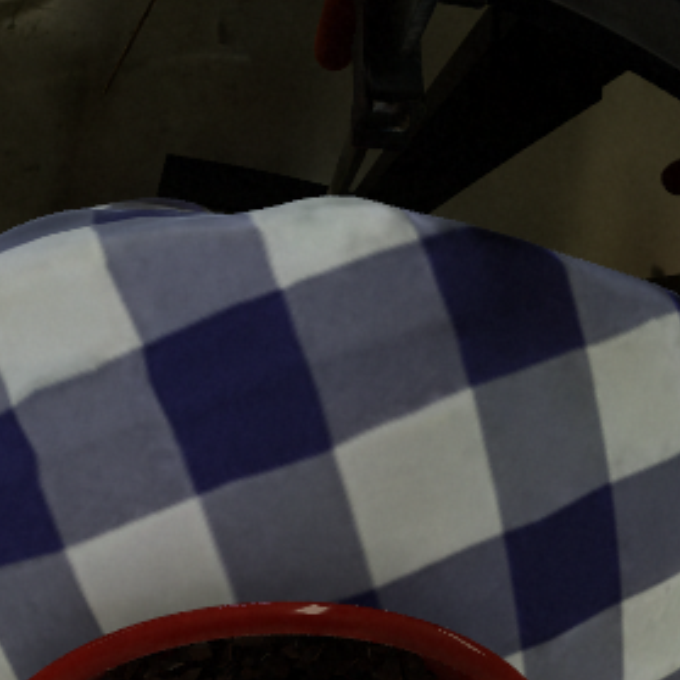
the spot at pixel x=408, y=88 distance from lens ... 6.8 inches
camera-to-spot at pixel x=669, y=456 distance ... 6.8 inches
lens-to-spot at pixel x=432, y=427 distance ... 6.3 inches
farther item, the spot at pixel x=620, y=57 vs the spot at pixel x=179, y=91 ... the spot at pixel x=179, y=91
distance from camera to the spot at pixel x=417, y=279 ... 6.3 inches
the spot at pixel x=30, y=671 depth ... 5.5 inches
